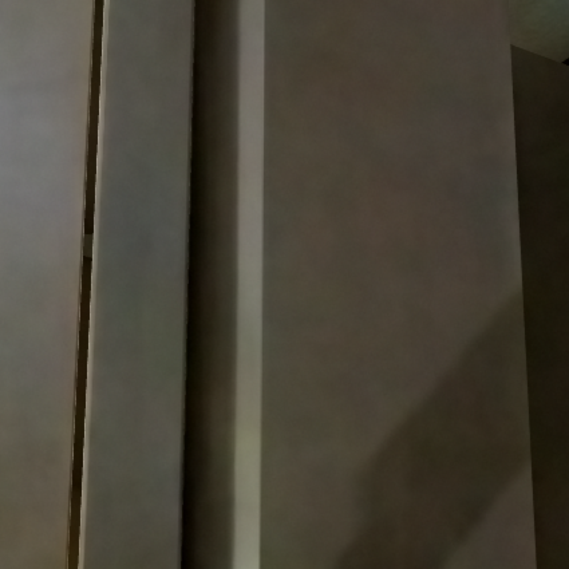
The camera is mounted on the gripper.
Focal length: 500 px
Q1. Judging by depth only, is the surface at (249, 398) nearer to the viewer than the surface at (2, 386)? True or false?
A1. true

Q2. Judging by depth only, is the surface at (91, 379) nearer to the viewer than the surface at (253, 287)? True or false?
A2. true

Q3. Judging by depth only, is the surface at (546, 232) nearer to the viewer than the surface at (347, 564)? True or false?
A3. false

Q4. If I'm looking through this camera, how far away is the surface at (355, 409)?
A4. Relative to the camera, the surface at (355, 409) sits at a depth of 144 mm.

Q5. How far do you reckon the surface at (249, 398) is from the surface at (546, 232)?
A5. Going straight from the surface at (249, 398) to the surface at (546, 232) covers 283 mm.

Q6. distance from the surface at (91, 379) to the surface at (253, 287)?
A6. distance from the surface at (91, 379) to the surface at (253, 287) is roughly 48 mm

